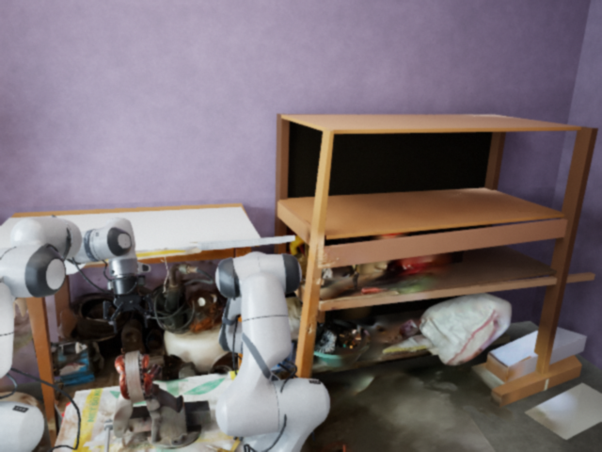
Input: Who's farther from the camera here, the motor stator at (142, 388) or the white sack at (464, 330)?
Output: The white sack
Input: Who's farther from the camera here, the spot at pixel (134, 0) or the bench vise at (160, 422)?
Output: The spot at pixel (134, 0)
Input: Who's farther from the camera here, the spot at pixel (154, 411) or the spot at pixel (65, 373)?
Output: The spot at pixel (65, 373)
